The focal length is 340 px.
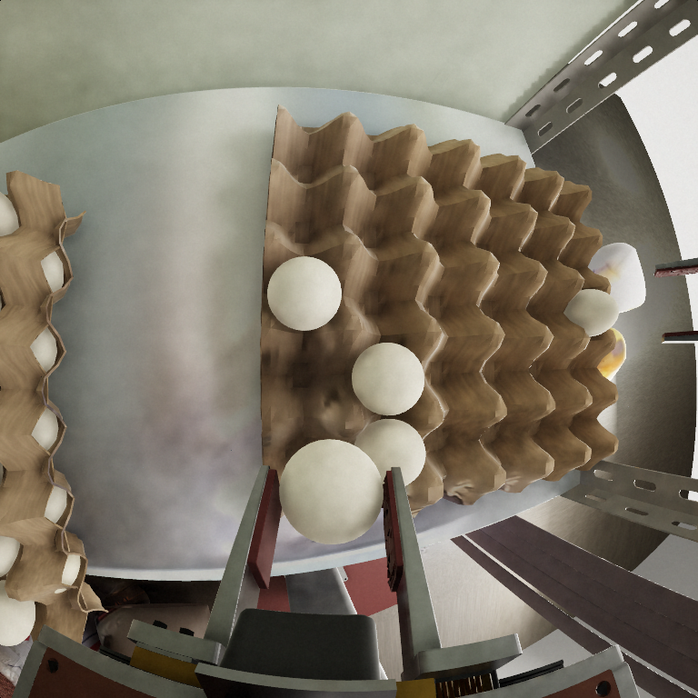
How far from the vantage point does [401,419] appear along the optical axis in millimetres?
204

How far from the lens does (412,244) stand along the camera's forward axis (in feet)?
0.679

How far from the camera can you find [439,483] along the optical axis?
0.188 meters

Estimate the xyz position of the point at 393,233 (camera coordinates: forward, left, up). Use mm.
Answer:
(231, -31, 83)

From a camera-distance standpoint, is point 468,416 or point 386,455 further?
point 468,416

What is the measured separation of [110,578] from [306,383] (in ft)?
5.080

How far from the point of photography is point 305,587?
27.05 inches

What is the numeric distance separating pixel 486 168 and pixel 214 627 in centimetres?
32.9

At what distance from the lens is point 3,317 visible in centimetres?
11.9

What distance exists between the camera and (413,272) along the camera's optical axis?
0.681 ft

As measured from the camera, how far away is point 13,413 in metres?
0.121

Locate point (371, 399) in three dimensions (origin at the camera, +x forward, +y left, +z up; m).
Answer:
(0.181, -0.012, -0.027)

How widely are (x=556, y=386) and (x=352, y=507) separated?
0.733 ft

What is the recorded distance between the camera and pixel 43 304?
14.2 centimetres

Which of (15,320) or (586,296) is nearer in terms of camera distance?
(15,320)

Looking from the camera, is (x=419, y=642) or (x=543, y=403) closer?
(x=419, y=642)

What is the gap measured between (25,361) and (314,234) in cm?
20.4
